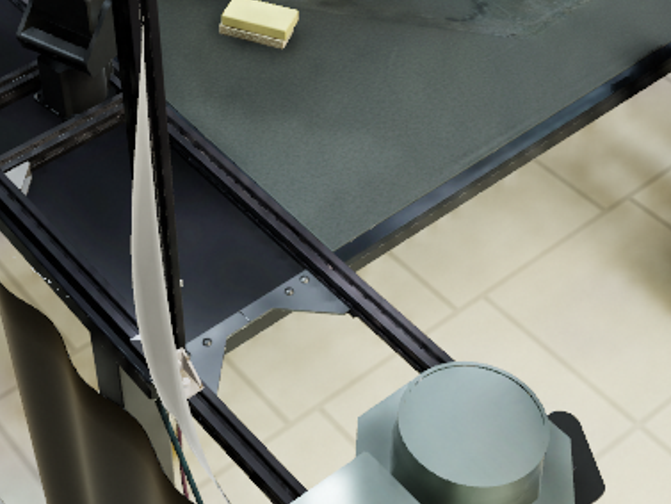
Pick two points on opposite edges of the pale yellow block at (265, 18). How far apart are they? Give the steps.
Real size ≈ 7.4 cm
Edges: (225, 8), (295, 26)
Size in pixels = √((295 - 225)² + (26 - 8)²) = 72 px
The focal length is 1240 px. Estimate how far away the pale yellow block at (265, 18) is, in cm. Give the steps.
Distance = focal length × real size / size in pixels = 1240 × 7.4 / 72 = 127.4 cm
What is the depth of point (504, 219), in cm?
209.9
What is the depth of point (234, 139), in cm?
116.9
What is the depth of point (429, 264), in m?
2.043
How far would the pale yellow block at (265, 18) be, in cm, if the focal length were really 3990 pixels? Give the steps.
Distance = focal length × real size / size in pixels = 3990 × 7.4 / 72 = 410.1 cm
